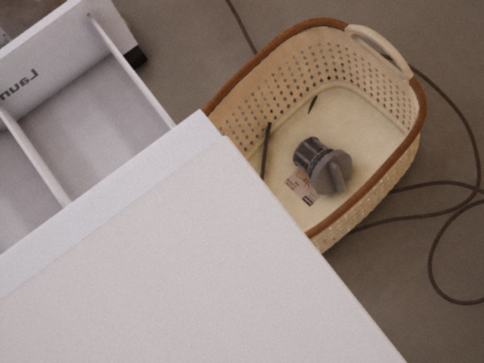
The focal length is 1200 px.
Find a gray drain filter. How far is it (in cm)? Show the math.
Position in the image: (327, 162)
Opposite edges: (293, 154), (346, 179)
Apparent span = sqrt((346 - 293)^2 + (179 - 154)^2) = 59 px
Physical span ≈ 7.8 cm
Distance from the camera = focal length * physical span / apparent span = 1200 * 7.8 / 59 = 158.6 cm
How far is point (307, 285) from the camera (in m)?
0.685
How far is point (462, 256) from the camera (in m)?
1.552
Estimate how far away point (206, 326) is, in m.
0.689
